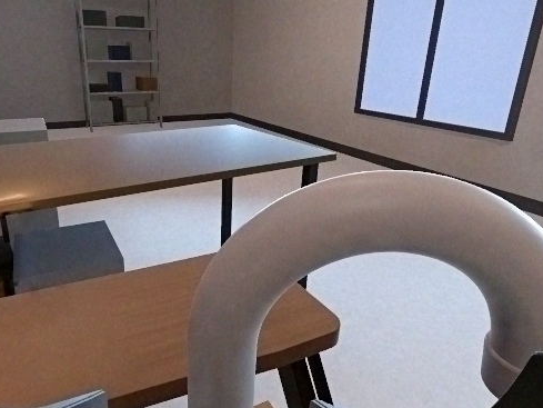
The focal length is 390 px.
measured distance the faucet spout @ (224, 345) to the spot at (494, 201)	6.4 cm
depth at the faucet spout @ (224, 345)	9.0 cm
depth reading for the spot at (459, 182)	8.7 cm
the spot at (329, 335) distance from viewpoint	30.4 cm
